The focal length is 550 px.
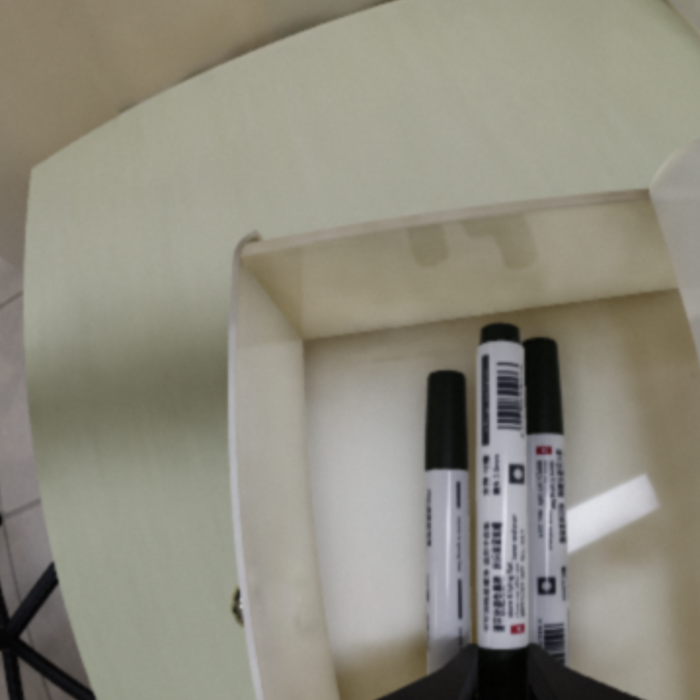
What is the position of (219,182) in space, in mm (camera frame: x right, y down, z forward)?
(-99, -118, 384)

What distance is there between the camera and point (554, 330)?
0.207 metres

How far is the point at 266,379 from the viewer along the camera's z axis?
0.180m

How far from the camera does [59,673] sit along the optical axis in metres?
0.958

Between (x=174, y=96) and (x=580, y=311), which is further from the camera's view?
(x=174, y=96)

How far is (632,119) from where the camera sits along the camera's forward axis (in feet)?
1.062

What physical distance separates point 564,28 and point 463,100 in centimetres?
11.9

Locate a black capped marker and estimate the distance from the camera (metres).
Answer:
(505,426), 0.160 metres

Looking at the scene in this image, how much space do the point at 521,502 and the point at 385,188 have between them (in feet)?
0.810

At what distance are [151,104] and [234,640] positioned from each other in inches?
16.47

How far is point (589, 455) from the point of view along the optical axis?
0.188 metres

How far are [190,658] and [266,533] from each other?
0.190m

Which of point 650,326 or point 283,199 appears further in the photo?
point 283,199

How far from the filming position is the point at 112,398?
0.347 meters

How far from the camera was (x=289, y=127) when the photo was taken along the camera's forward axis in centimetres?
38.7

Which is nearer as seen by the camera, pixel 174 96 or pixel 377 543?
pixel 377 543

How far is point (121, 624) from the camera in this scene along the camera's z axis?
29.8cm

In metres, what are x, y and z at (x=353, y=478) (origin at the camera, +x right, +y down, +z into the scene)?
(0.000, 0.049, 0.208)
